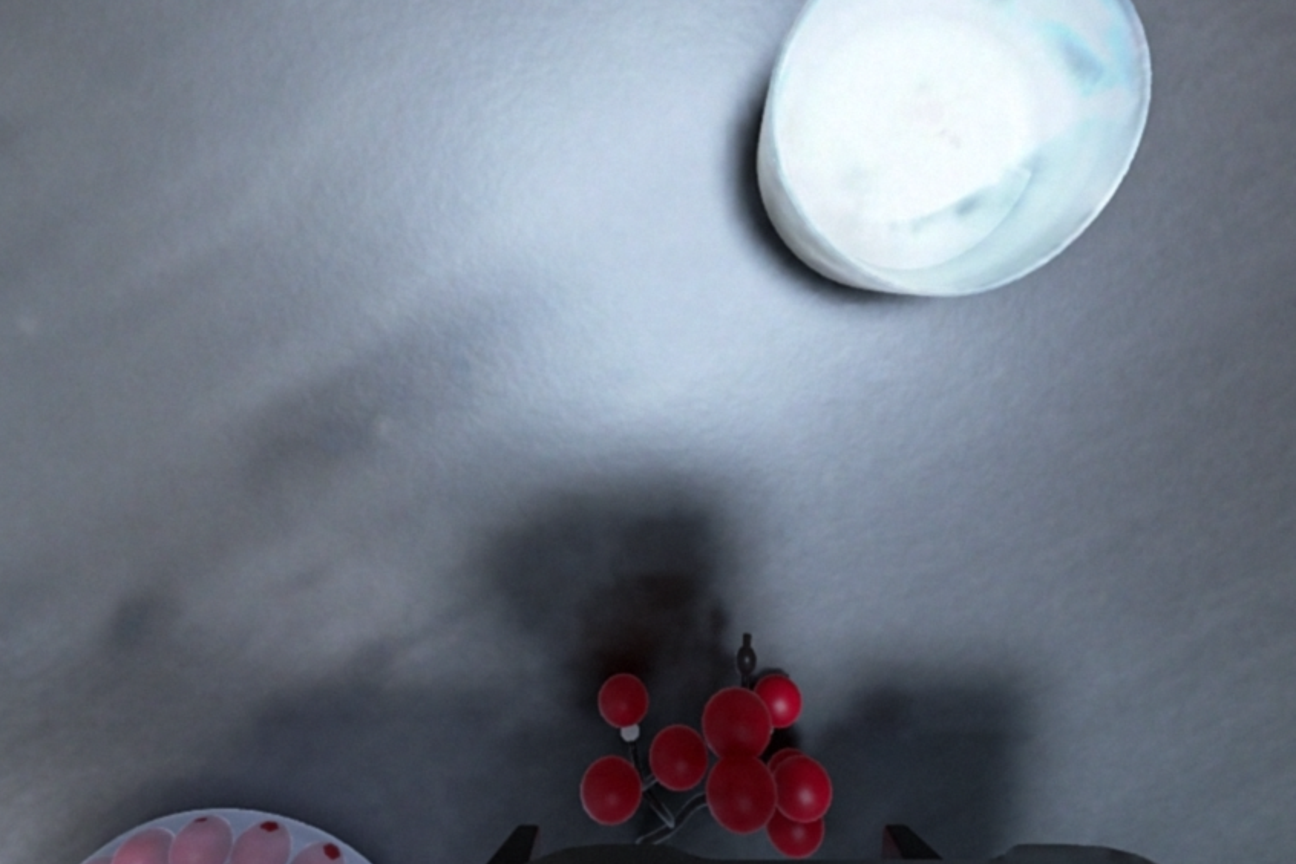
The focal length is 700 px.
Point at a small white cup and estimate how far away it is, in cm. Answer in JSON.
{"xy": [994, 146], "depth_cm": 13.3}
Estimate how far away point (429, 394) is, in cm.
15.8
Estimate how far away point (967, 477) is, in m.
0.165
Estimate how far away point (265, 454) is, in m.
0.159
